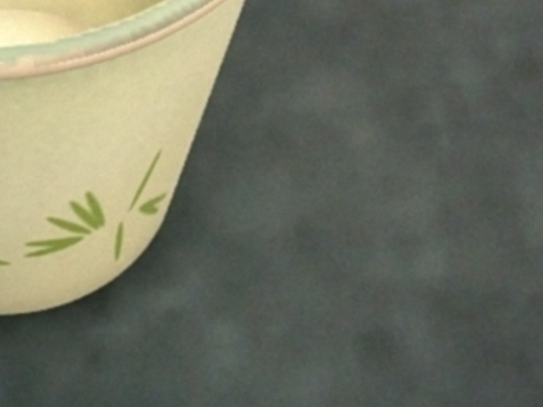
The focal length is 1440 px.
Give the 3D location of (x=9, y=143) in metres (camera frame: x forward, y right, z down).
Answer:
(0.160, -0.029, -0.007)

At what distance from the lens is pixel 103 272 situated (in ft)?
0.690

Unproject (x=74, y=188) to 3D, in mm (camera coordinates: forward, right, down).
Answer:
(176, -24, -2)

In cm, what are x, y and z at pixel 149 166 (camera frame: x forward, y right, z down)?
(18.5, -1.6, -0.5)

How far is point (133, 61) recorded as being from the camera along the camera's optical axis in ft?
0.501

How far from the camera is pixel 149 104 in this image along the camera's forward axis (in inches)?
6.54

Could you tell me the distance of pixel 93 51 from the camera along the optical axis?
14.2cm

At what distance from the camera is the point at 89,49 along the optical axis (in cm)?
14.1

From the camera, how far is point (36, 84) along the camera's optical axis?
14.8 cm

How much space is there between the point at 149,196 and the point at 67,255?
14 mm

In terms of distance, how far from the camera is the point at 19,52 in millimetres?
140

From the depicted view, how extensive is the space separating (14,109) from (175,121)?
0.030 meters

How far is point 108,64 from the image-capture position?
0.150 m

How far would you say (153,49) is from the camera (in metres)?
0.153
